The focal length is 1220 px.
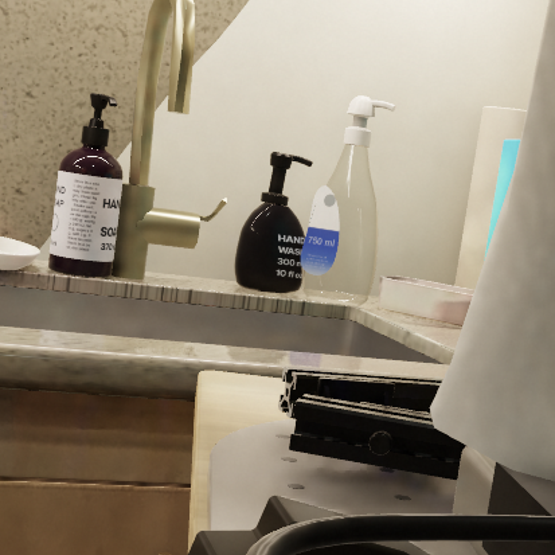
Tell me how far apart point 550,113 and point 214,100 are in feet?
4.274

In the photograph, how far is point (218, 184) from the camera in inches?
64.36

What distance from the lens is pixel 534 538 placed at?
0.777ft

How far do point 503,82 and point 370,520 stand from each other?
62.20 inches

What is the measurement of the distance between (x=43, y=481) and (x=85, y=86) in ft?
2.309

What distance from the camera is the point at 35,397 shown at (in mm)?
982

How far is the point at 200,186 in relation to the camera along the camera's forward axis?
64.09 inches

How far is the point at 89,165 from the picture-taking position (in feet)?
4.713

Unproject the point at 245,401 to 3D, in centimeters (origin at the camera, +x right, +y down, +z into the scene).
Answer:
(-1.7, 6.5, 63.6)

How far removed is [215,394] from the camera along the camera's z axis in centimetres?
64.4

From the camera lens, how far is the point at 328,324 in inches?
60.99

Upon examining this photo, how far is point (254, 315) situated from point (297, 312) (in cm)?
5.5

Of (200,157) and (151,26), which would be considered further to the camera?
(200,157)

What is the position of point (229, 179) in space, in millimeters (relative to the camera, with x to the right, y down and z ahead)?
(-64, -130, 1638)

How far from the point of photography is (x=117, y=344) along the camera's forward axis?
3.346 ft

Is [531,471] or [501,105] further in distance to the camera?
[501,105]

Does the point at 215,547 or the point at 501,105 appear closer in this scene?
the point at 215,547
